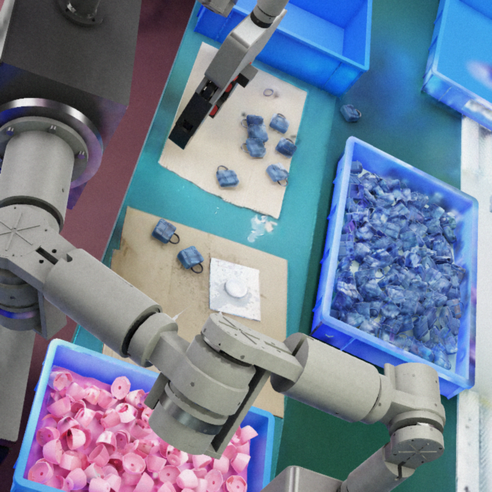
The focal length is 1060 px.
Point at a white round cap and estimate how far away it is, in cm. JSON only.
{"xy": [234, 284], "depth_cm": 199.7}
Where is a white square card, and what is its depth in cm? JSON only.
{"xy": [252, 298], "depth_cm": 201.0}
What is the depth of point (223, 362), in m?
1.135
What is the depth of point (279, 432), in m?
1.864
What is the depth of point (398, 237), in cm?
227.5
